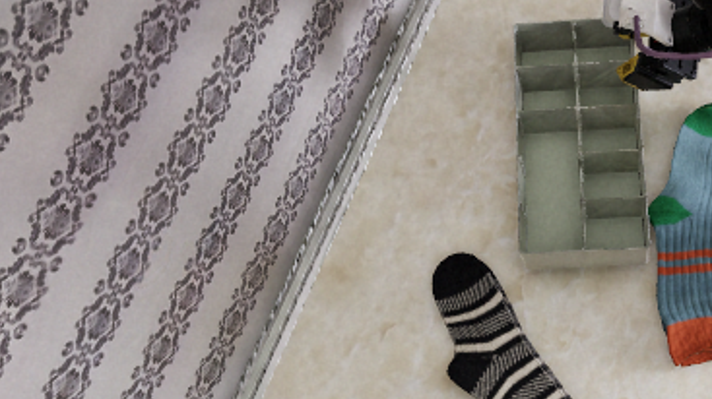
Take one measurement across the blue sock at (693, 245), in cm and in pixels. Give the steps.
Physical span ≈ 31.1 cm
Edge pixels: (693, 110), (693, 354)
Span in pixels = 354 − 110 = 244 px
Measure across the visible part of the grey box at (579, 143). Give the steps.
Physical span ≈ 32.5 cm
Edge pixels: (574, 19), (585, 266)
Span in pixels = √((585 − 574)² + (266 − 19)²) = 247 px
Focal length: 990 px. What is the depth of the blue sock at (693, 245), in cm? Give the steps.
Distance = focal length × physical span ÷ span in pixels = 990 × 31.1 ÷ 244 = 126.2 cm
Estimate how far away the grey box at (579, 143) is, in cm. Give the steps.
Distance = focal length × physical span ÷ span in pixels = 990 × 32.5 ÷ 247 = 130.3 cm
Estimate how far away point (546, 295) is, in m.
1.228
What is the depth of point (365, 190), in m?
1.308
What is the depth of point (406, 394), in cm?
119.9
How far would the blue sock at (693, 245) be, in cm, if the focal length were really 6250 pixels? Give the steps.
Distance = focal length × physical span ÷ span in pixels = 6250 × 31.1 ÷ 244 = 796.6 cm
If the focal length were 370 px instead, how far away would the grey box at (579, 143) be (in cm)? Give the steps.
Distance = focal length × physical span ÷ span in pixels = 370 × 32.5 ÷ 247 = 48.7 cm
